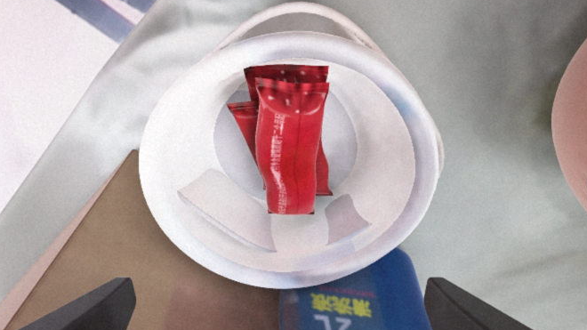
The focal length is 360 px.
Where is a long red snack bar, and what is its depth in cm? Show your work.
Pixel: (279, 169)
Edges: (256, 145), (318, 149)
Size in pixels = sqrt((318 - 256)**2 + (149 - 145)**2) = 62 px
Physical size ~ 3.9 cm
Distance from the camera = focal length * physical size / size in pixels = 360 * 3.9 / 62 = 22.6 cm
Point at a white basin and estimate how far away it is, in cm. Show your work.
Pixel: (245, 218)
Edges: (193, 180), (272, 237)
Size in pixels = sqrt((272 - 193)**2 + (237 - 180)**2) = 97 px
Physical size ~ 8.0 cm
Distance from the camera = focal length * physical size / size in pixels = 360 * 8.0 / 97 = 29.7 cm
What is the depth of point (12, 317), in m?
0.174
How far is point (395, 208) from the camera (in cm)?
25.6
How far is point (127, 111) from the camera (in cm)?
28.4
